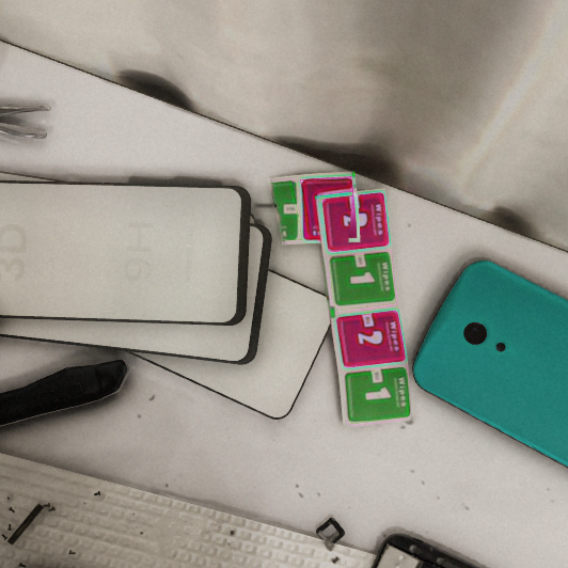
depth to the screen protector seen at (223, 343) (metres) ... 0.44
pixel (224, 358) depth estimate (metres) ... 0.44
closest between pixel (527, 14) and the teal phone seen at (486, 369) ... pixel (527, 14)
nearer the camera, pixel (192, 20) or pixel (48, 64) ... pixel (192, 20)
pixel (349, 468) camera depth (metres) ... 0.43
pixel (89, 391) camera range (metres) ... 0.43
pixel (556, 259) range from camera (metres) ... 0.45
